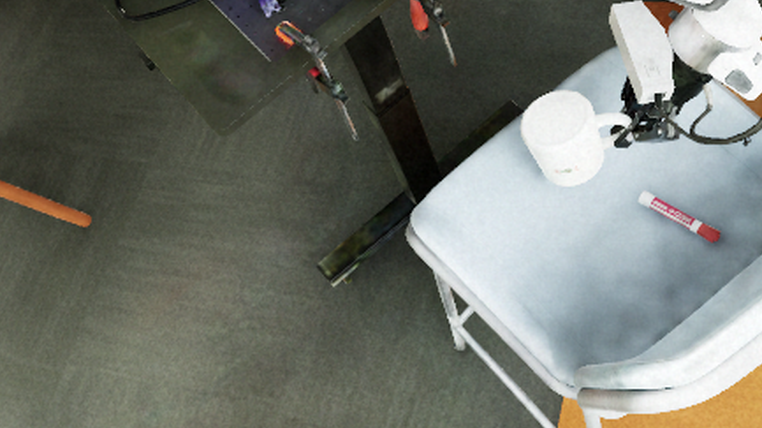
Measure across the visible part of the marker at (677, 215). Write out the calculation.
Real size ~ 9.0 cm
Edge pixels: (640, 195), (698, 227)
Size in pixels = sqrt((698 - 640)**2 + (227 - 195)**2) = 66 px
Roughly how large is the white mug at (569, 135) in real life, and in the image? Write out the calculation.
Real size ~ 12.8 cm
Edge pixels: (528, 107), (603, 158)
Size in pixels = sqrt((603 - 528)**2 + (158 - 107)**2) = 91 px
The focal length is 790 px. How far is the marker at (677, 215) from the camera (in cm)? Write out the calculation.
Distance from the camera = focal length * real size / size in pixels = 790 * 9.0 / 66 = 107.7 cm
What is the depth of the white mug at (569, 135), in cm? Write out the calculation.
Distance from the camera = focal length * real size / size in pixels = 790 * 12.8 / 91 = 111.1 cm
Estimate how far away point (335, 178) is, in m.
2.028
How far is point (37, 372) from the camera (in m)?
2.025
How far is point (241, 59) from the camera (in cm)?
124.9
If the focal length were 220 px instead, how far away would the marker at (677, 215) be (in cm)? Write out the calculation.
Distance from the camera = focal length * real size / size in pixels = 220 * 9.0 / 66 = 30.0 cm
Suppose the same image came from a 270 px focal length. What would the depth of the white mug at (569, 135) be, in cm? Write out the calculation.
Distance from the camera = focal length * real size / size in pixels = 270 * 12.8 / 91 = 38.0 cm
